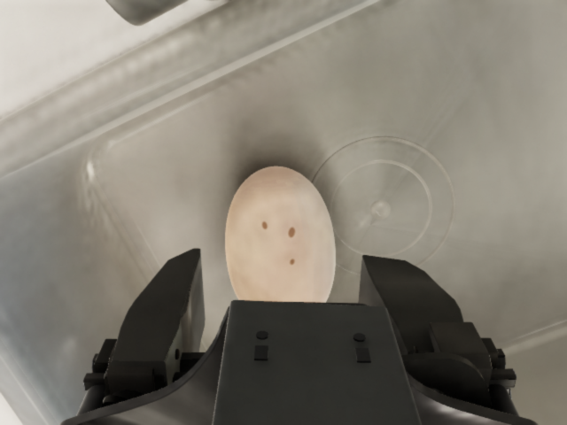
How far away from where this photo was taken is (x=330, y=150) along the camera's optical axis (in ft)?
0.747

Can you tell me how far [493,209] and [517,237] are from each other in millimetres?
16

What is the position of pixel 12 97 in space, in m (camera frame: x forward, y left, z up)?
(0.162, 0.073, 0.031)

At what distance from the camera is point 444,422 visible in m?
0.118

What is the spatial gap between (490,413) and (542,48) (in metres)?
0.144

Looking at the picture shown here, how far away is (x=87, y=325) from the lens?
21.0 centimetres

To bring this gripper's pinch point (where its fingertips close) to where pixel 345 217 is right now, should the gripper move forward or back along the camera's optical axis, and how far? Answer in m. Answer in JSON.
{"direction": "forward", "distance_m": 0.054}

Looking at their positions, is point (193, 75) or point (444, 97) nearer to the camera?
point (193, 75)

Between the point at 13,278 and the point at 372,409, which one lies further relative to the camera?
the point at 13,278

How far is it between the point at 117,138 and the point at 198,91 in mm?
37

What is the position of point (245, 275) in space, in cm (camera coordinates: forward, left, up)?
(21.1, 1.3, -2.2)

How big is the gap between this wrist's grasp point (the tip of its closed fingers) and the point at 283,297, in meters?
0.028

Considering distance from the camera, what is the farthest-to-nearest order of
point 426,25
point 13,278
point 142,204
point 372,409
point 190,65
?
point 142,204 > point 426,25 > point 13,278 > point 190,65 > point 372,409

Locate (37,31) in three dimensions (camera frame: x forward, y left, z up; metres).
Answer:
(0.156, 0.064, 0.047)

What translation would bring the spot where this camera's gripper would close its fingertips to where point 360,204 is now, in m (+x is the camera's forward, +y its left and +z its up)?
(0.052, -0.030, 0.027)

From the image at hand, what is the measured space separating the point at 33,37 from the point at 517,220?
0.590ft

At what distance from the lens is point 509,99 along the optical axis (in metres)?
0.219

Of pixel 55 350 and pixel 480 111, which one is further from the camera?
pixel 480 111

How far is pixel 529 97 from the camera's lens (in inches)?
8.60

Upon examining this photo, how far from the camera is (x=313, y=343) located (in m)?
0.095

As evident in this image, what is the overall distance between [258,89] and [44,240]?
0.092 m

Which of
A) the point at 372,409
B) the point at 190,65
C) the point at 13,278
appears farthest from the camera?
the point at 13,278

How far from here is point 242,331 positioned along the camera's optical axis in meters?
0.097

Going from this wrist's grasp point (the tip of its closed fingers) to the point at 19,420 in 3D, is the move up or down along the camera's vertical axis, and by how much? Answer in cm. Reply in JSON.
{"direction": "down", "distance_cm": 4.3}

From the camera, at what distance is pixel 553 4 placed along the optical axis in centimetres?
20.8

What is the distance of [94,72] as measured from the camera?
0.156m

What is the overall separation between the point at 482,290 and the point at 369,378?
0.561 ft
